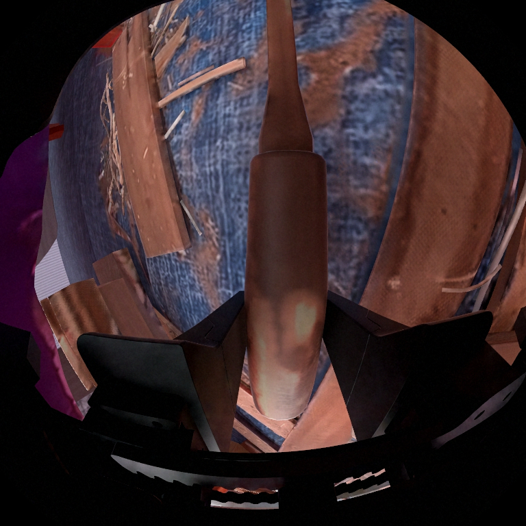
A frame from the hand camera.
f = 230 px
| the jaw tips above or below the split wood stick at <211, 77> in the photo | below |
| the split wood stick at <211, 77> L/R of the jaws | left |
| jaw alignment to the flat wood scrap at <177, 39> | 77 mm left; 190 mm up |
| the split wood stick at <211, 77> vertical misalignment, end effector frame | 132 mm up |
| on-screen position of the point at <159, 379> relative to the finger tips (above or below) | below |
